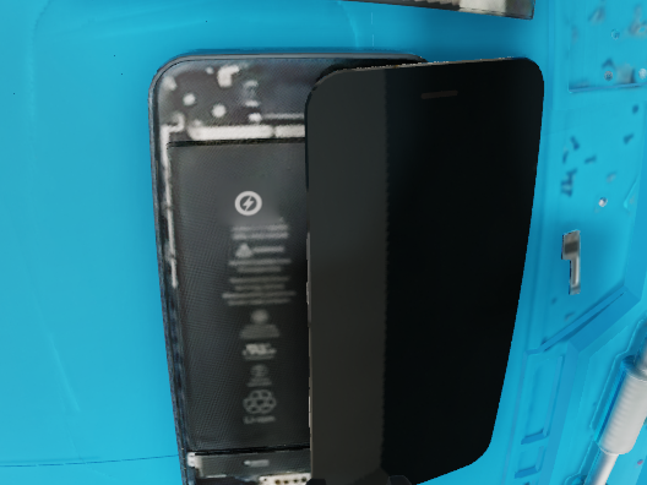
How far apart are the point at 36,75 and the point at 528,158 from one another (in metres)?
0.12

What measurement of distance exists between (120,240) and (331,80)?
0.07 metres

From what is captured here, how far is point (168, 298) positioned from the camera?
15.2cm

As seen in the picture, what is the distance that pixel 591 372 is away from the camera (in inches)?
7.84

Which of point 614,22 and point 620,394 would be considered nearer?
point 614,22

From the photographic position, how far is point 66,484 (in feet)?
0.59

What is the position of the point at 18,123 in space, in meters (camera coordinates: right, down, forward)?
(-0.071, -0.027, 0.130)

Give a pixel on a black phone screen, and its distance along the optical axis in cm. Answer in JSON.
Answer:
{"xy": [434, 136], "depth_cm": 13.9}

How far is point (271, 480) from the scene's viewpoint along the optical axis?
187mm

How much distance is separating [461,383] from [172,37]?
0.13m

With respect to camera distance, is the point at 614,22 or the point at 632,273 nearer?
the point at 614,22

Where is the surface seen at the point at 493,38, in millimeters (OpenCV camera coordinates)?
(42, -49, 142)

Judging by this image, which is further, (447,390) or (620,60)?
(447,390)

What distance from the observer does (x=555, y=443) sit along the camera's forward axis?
0.20 meters

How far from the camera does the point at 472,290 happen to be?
0.16m

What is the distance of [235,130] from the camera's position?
5.36 inches

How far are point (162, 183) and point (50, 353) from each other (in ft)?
0.20

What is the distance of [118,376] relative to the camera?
16.5 cm
